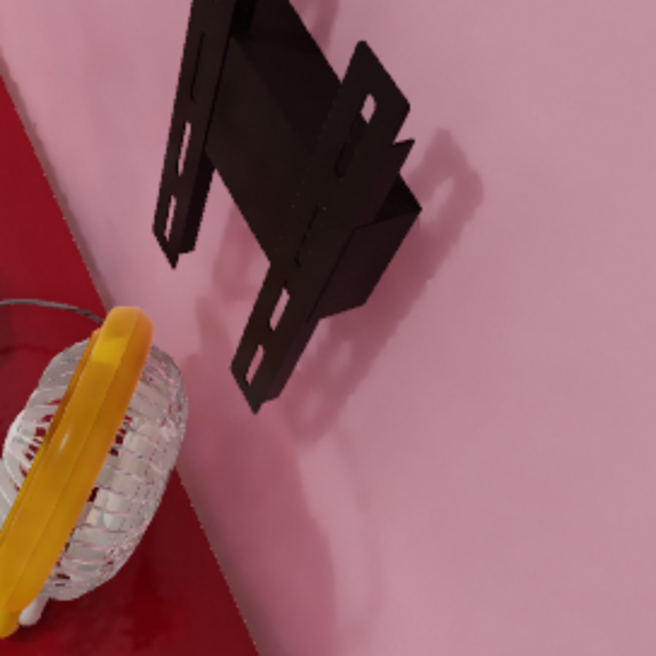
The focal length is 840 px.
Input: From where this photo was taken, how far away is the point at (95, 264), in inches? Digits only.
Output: 36.0
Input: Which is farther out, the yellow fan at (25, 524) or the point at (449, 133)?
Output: yellow fan at (25, 524)
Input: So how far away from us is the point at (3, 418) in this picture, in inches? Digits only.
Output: 30.3
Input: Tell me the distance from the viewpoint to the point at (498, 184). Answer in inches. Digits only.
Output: 13.5
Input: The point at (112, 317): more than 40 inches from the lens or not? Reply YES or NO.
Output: NO
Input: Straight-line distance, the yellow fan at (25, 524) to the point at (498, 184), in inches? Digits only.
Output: 13.8
